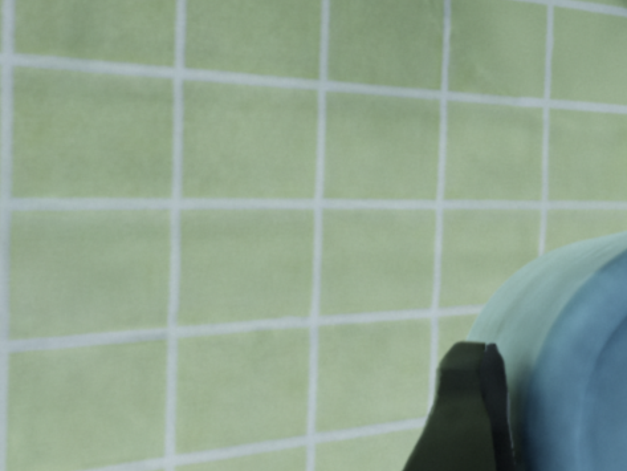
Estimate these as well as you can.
I'd like to know how much farther point (408, 285) is than point (100, 36) from where the camera is. 2.0 inches.
From this vantage point, how far off is point (366, 4)? 10.3 inches.
Can you tell if point (279, 215) is closer to the camera than point (622, 81)? True or false? True.
Point (334, 333): less than 20 inches from camera? True or false? True.
